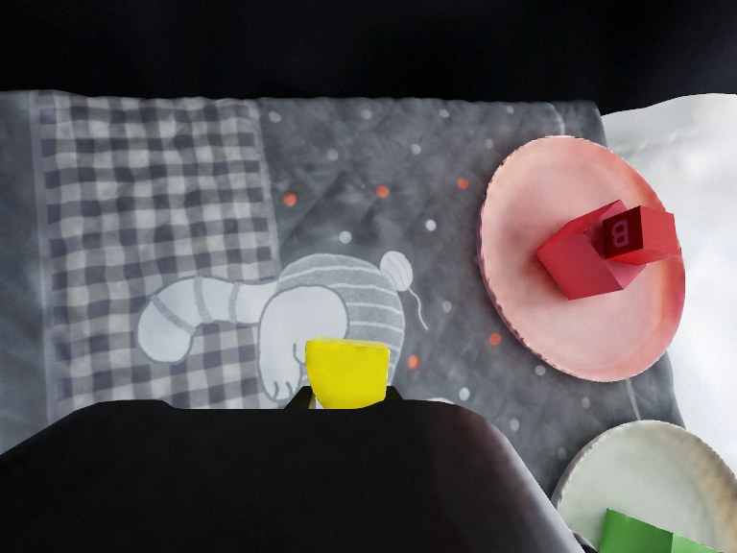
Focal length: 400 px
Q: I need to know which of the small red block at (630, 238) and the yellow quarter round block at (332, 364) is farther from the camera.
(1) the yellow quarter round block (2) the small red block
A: (2)
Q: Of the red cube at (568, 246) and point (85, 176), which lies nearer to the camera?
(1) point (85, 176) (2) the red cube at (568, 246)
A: (1)
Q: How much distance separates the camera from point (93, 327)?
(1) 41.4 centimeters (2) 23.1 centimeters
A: (2)
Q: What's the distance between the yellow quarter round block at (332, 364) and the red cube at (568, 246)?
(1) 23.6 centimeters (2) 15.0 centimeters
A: (1)
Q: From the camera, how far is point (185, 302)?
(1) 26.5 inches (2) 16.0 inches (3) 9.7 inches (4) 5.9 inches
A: (3)
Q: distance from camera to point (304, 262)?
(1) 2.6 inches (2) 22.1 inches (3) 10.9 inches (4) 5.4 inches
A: (3)
